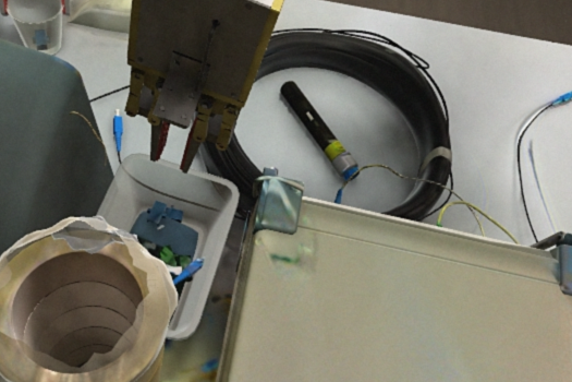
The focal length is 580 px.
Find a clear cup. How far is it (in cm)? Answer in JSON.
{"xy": [28, 7], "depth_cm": 71.7}
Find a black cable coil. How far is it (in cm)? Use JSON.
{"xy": [399, 92], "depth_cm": 75.8}
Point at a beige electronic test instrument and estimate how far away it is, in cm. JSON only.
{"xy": [409, 331], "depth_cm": 42.4}
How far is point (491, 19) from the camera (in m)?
2.08
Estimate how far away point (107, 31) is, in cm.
77.1
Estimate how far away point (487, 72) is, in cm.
84.5
